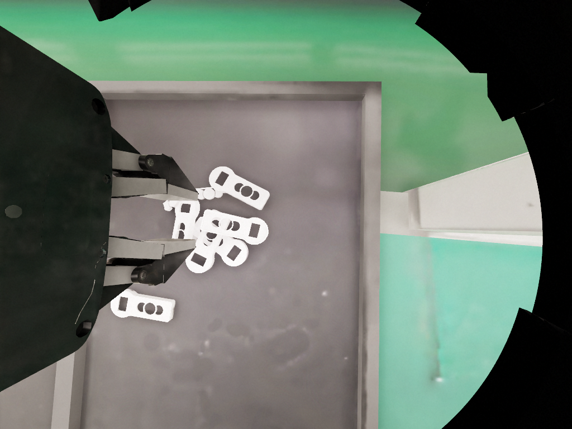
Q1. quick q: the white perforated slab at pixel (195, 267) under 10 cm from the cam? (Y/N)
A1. N

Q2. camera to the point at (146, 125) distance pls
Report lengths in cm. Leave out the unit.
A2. 22

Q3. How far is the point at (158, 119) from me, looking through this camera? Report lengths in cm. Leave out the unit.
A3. 22

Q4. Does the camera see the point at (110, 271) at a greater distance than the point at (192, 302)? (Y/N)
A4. N

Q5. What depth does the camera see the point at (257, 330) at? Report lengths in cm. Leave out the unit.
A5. 20

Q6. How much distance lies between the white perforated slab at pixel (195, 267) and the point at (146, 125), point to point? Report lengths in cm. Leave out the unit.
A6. 15

